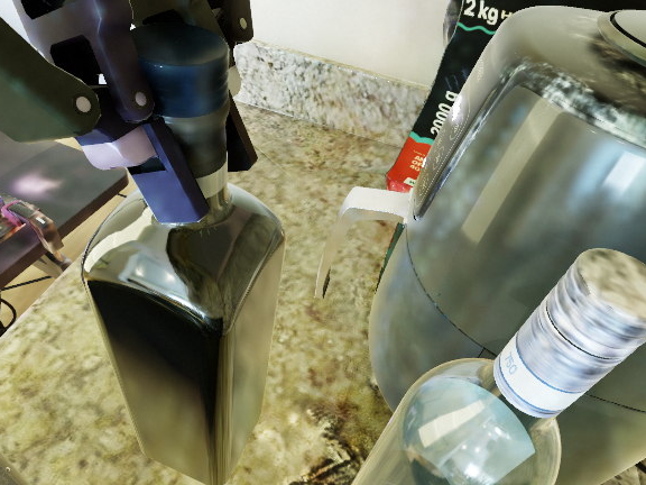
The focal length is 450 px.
How far is it from the olive oil bottle at (x=177, y=369) over to the surface at (x=459, y=60)? In meters, please.

~0.465 metres.

How far is it from the air fryer at (x=402, y=354) over to the surface at (x=173, y=39)? In meters, please.

~0.274 metres.

How far is it from the surface at (x=448, y=166) over to the surface at (x=237, y=56)? In meters, please.

~0.548 metres.

How far is it from the surface at (x=81, y=232) over to the surface at (x=608, y=243)? In meters, please.

~1.841 metres.

Where along the depth axis is the olive oil bottle at (x=177, y=369), counting from the camera? In meters, please.

~0.214 metres.

